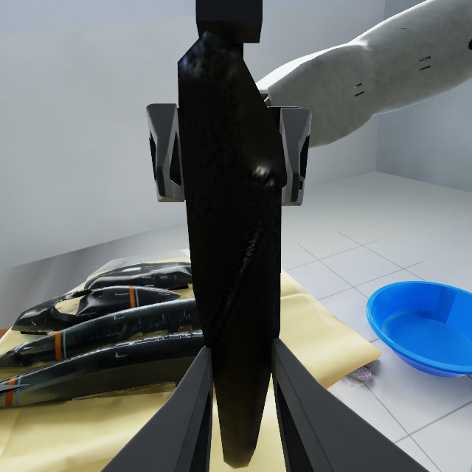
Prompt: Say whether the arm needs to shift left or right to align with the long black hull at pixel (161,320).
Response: Left

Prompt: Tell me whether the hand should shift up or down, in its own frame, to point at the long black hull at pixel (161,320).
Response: Down

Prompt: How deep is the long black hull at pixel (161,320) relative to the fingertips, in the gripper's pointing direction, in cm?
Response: About 26 cm

